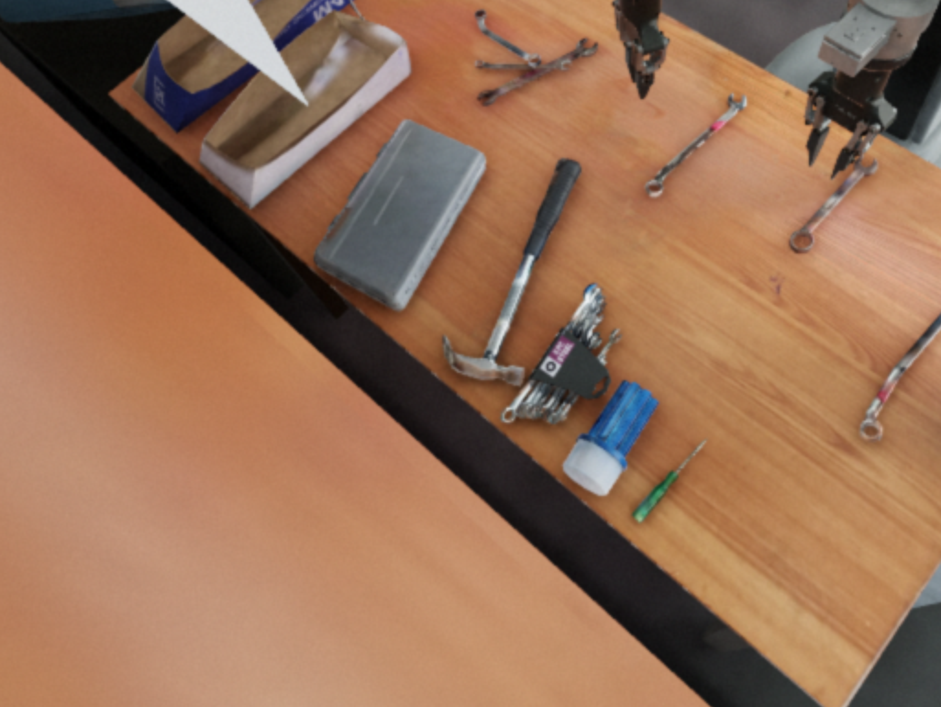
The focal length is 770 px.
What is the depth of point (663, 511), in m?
0.827
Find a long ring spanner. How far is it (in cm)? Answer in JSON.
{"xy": [890, 386], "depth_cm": 85.2}
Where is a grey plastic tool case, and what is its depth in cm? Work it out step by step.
Position in the image: (384, 250)
Opposite edges: (354, 288), (443, 135)
Size in pixels = sqrt((443 - 354)^2 + (288 - 135)^2) = 177 px
Real size: about 23.3 cm
Distance from the camera = focal length * real size / size in pixels = 770 * 23.3 / 177 = 101.4 cm
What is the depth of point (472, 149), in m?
0.996
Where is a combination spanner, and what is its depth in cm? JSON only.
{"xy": [853, 175], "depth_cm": 96.7}
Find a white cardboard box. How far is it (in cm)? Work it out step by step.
Position in the image: (336, 81)
Opposite edges: (213, 174), (386, 27)
Size in pixels = sqrt((386 - 213)^2 + (174 - 27)^2) = 227 px
Real size: about 31.2 cm
Distance from the camera = focal length * real size / size in pixels = 770 * 31.2 / 227 = 105.8 cm
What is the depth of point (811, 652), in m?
0.760
